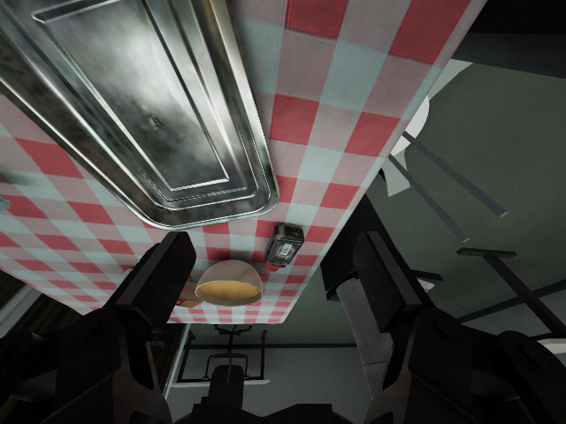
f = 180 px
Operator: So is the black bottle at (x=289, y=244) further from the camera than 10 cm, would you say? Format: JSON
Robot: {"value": true}
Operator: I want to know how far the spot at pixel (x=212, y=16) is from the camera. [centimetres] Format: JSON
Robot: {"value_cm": 11.4}
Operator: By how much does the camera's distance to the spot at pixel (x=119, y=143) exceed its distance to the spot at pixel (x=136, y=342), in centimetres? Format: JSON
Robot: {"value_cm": 11.8}
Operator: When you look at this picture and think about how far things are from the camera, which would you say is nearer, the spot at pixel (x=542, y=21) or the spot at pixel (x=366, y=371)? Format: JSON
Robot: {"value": "spot at pixel (x=542, y=21)"}
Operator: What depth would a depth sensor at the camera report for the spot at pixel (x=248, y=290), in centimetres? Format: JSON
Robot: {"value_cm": 34.2}
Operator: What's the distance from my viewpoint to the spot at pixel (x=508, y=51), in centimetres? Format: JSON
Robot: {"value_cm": 26.5}
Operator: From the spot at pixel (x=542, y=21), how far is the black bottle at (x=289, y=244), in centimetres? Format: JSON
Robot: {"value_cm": 37.0}
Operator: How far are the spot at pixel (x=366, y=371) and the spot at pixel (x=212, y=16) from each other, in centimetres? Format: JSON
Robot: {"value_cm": 49.6}
